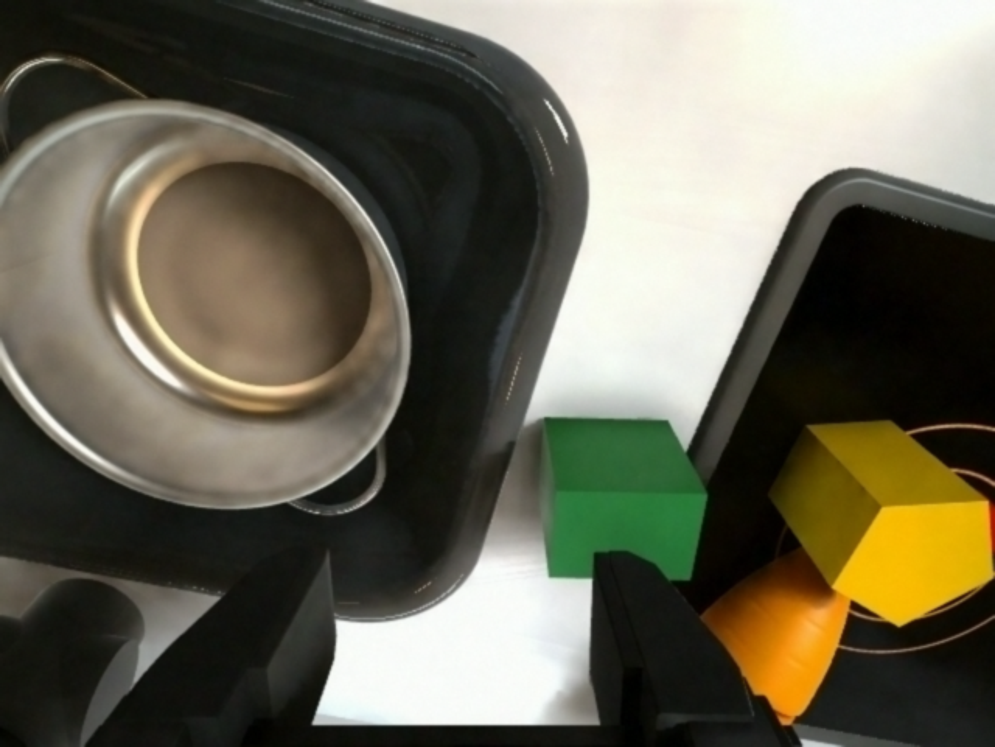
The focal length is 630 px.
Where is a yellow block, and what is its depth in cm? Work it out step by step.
Pixel: (846, 487)
Edges: (830, 584), (935, 457)
Size in the image = sqrt((935 - 830)^2 + (584 - 457)^2) = 165 px
True size ≈ 4.4 cm
Distance = focal length * true size / size in the image = 630 * 4.4 / 165 = 16.8 cm
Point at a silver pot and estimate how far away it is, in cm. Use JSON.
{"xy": [126, 271], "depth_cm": 22.5}
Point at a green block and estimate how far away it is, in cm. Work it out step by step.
Pixel: (599, 462)
Edges: (539, 497), (707, 500)
Size in the image = sqrt((707 - 539)^2 + (500 - 497)^2) = 168 px
True size ≈ 4.6 cm
Distance = focal length * true size / size in the image = 630 * 4.6 / 168 = 17.2 cm
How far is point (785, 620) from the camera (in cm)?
18.1
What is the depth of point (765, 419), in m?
0.184
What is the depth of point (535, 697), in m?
0.235
